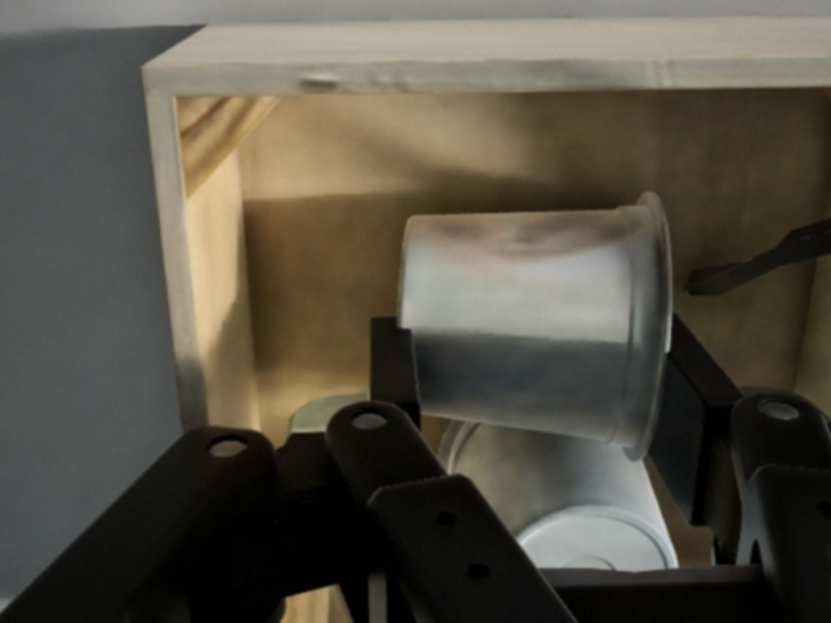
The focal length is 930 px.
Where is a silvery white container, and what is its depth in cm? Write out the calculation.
Position in the image: (515, 355)
Edges: (397, 326), (670, 326)
Span in pixels = 670 - 397 = 273 px
Physical span ≈ 4.5 cm
Depth = focal length × physical span / span in pixels = 930 × 4.5 / 273 = 15.3 cm
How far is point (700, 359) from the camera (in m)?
0.15
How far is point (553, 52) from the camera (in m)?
0.13
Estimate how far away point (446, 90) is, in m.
0.13
